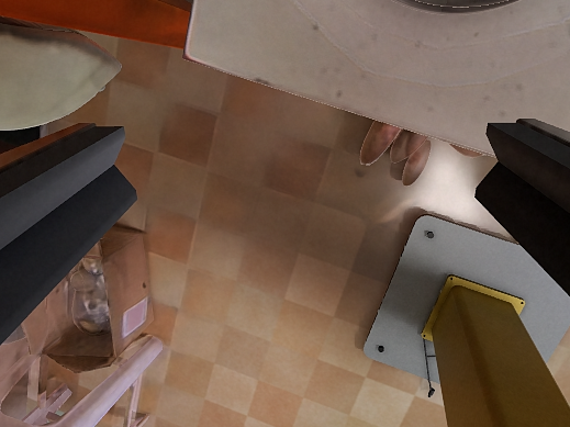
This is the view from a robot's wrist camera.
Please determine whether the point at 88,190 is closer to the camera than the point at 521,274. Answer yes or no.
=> Yes.
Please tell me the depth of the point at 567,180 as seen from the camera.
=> About 2.9 in.
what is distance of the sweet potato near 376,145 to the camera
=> About 38.2 in.
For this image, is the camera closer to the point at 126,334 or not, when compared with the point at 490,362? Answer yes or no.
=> No.
